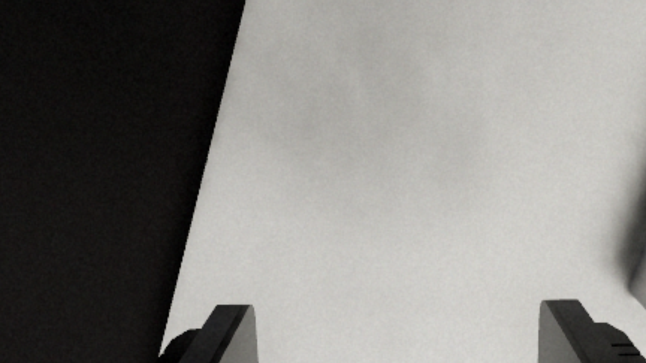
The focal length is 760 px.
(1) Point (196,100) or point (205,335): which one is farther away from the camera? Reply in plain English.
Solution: Point (196,100) is more distant.
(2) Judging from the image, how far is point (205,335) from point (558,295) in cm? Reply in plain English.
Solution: Best guess: 9.9 cm.
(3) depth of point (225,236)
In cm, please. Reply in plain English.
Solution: Point (225,236) sits about 19.7 cm away.
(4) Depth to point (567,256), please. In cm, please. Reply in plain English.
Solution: 18.9 cm from the camera.
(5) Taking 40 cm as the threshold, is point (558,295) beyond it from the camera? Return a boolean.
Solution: False
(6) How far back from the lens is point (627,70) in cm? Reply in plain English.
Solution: It's roughly 18.0 cm from the lens.
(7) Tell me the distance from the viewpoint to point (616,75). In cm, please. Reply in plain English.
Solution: Roughly 18.0 cm from the viewpoint.
